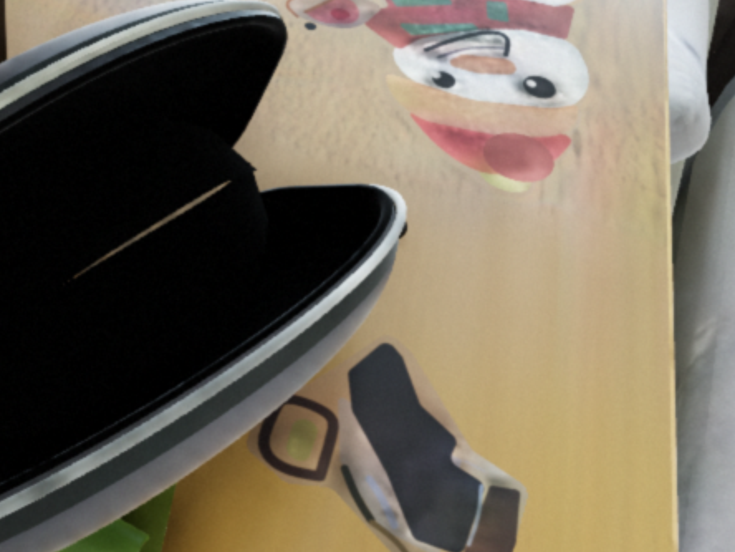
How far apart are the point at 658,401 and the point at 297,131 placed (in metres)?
0.127

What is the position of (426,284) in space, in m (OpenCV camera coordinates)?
(0.016, 0.002, 0.318)

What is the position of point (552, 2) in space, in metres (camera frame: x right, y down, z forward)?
(0.065, -0.096, 0.410)

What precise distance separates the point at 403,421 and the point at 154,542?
0.241 feet

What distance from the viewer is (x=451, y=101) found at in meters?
0.366

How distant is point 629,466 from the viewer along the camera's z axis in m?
0.295

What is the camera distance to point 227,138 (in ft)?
1.023

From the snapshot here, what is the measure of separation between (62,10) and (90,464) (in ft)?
0.672

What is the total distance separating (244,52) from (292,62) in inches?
2.76

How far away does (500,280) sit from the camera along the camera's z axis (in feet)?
1.064

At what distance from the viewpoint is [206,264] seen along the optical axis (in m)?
0.271

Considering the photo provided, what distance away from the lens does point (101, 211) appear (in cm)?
25.3

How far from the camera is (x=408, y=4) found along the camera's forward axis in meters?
0.393

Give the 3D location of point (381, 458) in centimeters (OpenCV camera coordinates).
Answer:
(0.3, 4.3, 28.2)

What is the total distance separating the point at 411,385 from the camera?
0.296 meters

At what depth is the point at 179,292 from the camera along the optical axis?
0.864 feet
